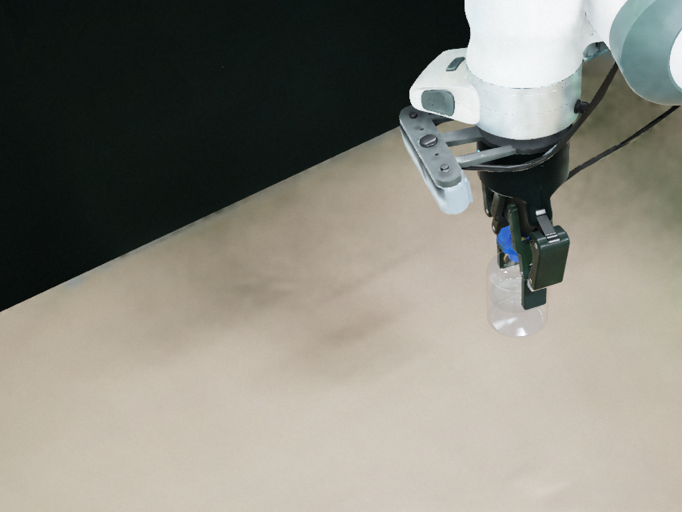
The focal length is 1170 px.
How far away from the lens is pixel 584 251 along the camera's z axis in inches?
52.43

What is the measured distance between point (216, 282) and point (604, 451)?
48.4cm

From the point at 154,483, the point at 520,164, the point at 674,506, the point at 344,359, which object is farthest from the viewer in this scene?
the point at 344,359

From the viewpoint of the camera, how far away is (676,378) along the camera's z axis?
46.23 inches

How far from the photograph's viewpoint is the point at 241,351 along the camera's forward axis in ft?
4.122

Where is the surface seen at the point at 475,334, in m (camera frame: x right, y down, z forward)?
(0.143, 0.084, 1.245)

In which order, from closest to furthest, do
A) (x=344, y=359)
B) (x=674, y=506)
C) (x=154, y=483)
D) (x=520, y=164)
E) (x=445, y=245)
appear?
1. (x=520, y=164)
2. (x=674, y=506)
3. (x=154, y=483)
4. (x=344, y=359)
5. (x=445, y=245)

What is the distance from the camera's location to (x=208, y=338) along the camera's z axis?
1276mm

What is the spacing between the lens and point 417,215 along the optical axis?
1.408 meters

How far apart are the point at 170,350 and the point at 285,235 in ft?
0.721

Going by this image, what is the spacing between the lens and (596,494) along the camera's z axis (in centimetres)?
107.4

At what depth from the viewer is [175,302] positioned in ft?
4.353

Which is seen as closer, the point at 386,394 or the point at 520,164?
the point at 520,164

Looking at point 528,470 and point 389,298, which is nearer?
point 528,470

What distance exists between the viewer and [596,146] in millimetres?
1483

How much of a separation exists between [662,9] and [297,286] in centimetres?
65.4

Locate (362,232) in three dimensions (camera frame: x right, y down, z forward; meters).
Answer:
(0.026, -0.028, 1.392)

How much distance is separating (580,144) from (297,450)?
59.2cm

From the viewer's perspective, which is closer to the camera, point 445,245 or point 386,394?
point 386,394

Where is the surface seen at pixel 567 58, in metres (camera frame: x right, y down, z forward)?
(0.167, -0.146, 0.861)

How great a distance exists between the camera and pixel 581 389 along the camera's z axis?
3.851 feet

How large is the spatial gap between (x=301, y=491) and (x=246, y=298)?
0.936 feet

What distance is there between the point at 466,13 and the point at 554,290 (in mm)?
497
